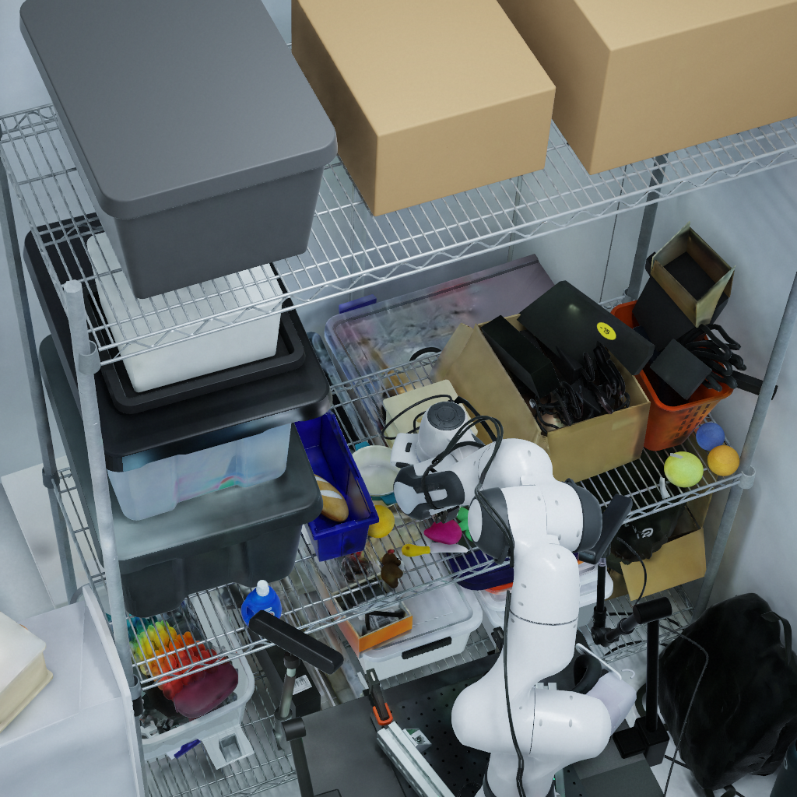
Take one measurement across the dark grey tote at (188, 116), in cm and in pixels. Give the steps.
True span ≈ 36.5 cm
Edges: (74, 162), (302, 71)
Span in the image = √((302 - 74)² + (162 - 71)²) = 245 px
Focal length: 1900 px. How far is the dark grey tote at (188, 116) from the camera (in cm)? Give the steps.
Distance = focal length · true span / span in the image = 1900 · 36.5 / 245 = 283.1 cm
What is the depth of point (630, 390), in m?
3.861
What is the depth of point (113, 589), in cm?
330.2
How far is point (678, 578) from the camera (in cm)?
427.2
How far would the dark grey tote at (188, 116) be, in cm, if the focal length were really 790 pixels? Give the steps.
Distance = focal length · true span / span in the image = 790 · 36.5 / 245 = 117.7 cm
